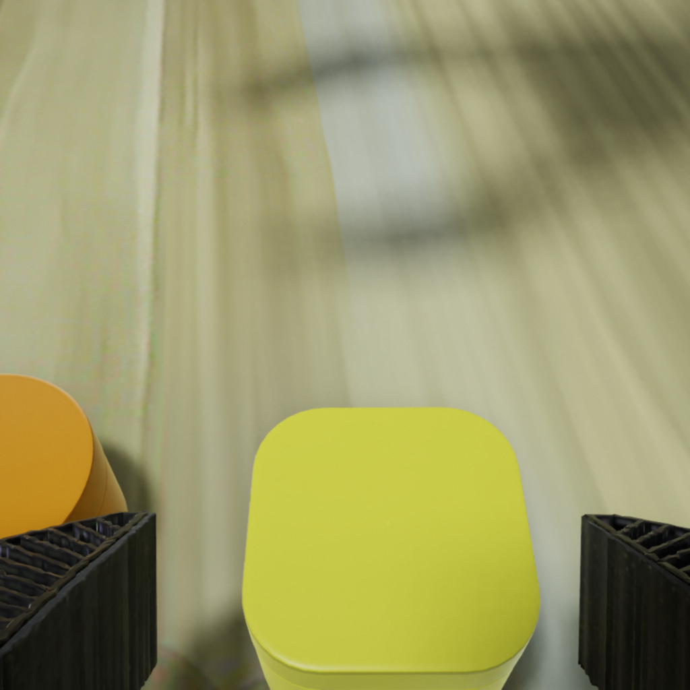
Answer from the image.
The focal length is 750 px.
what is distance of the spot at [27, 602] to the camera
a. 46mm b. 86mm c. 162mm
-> b
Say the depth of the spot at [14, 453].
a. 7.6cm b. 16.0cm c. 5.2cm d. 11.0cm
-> b
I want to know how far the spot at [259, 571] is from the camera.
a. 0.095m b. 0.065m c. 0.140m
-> c
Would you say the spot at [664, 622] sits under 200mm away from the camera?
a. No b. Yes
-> b
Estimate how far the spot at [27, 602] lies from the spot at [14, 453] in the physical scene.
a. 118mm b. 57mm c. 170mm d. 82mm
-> d
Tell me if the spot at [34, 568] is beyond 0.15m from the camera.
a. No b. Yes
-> a
